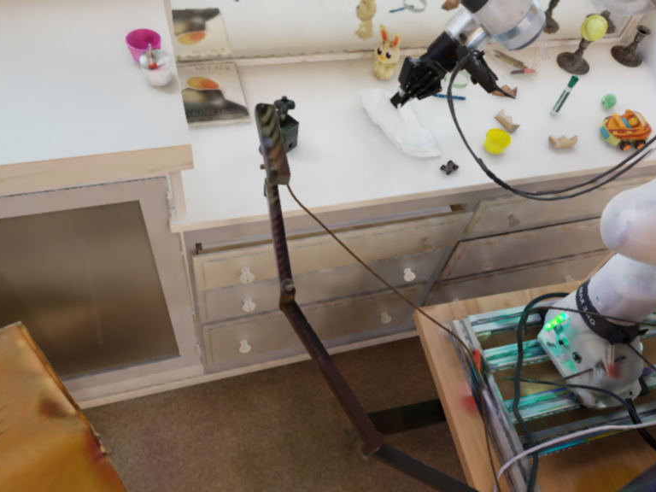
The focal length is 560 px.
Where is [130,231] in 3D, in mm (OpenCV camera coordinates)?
(-385, -29, 1112)

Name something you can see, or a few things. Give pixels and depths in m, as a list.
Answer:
- yellow bunny toy (386,55): 1.328 m
- drawer (467,253): 1.536 m
- white wrinkled sheet (377,103): 1.237 m

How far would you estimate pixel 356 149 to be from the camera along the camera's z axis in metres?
1.259

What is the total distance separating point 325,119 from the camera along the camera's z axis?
1298 millimetres

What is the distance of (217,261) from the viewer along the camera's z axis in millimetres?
1199

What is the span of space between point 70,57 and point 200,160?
0.301m

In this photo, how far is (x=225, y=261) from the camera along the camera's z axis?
1208 millimetres

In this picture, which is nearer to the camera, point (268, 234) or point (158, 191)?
point (158, 191)

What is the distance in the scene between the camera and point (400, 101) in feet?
3.899

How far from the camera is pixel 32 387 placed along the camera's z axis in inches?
42.36

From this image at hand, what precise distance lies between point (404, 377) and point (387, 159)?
0.914 m

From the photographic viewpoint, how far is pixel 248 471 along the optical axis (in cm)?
167.3

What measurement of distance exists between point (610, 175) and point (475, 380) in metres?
0.737

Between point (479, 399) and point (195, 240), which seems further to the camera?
point (195, 240)

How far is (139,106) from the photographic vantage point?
949mm

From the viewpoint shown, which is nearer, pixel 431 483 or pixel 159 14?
pixel 431 483

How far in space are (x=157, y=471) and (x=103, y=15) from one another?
1.226m

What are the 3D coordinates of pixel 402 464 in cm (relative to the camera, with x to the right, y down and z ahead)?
(11.0, 32.0, 82.2)
